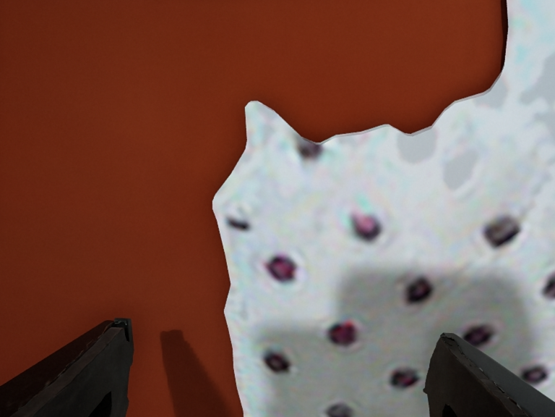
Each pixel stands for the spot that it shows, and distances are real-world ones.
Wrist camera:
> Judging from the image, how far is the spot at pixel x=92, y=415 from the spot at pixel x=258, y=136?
6.0cm.
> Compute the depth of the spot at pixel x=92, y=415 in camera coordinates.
8.5cm.
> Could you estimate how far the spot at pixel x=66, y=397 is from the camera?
6.6cm.
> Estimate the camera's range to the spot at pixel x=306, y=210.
9.8cm.
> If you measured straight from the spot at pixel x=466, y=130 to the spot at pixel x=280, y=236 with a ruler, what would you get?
4.3cm.
